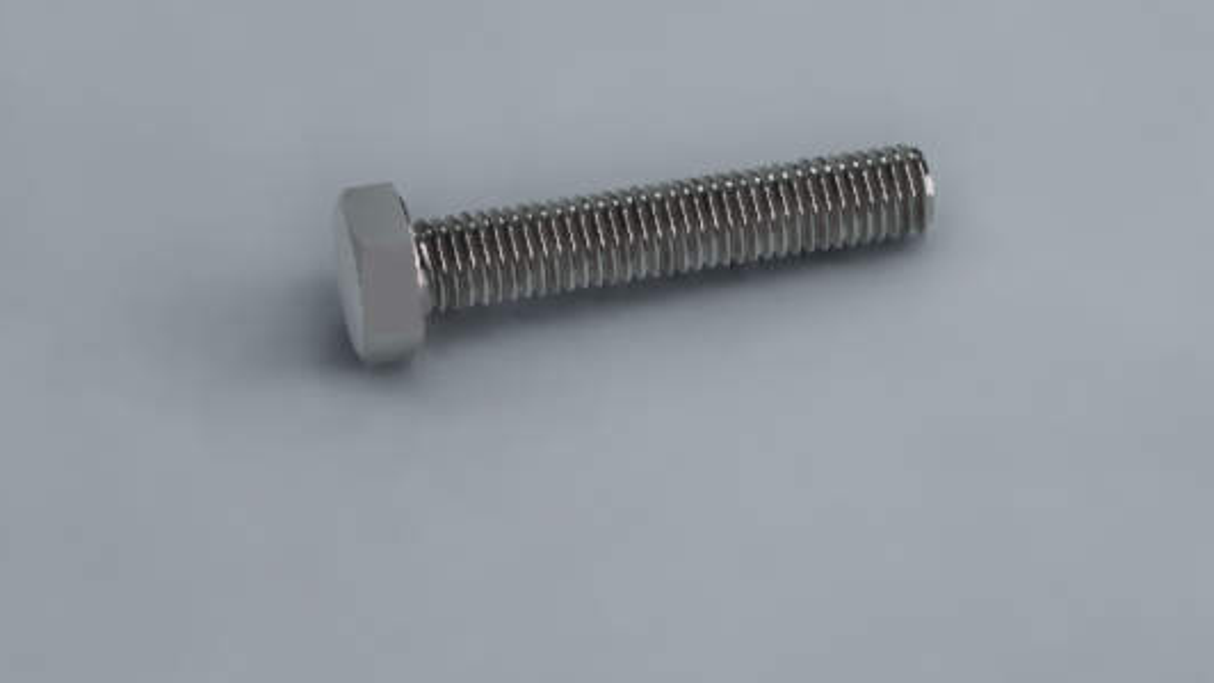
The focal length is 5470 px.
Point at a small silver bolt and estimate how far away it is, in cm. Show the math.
Pixel: (505, 250)
Endpoints: (337, 279), (930, 181)
Size in pixels = sqrt((930 - 337)^2 + (279 - 181)^2) = 601 px
Real size ≈ 6.3 cm
Distance = focal length * real size / size in pixels = 5470 * 6.3 / 601 = 57.3 cm
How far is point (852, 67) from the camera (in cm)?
59.1
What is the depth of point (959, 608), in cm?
52.8
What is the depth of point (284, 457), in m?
0.55
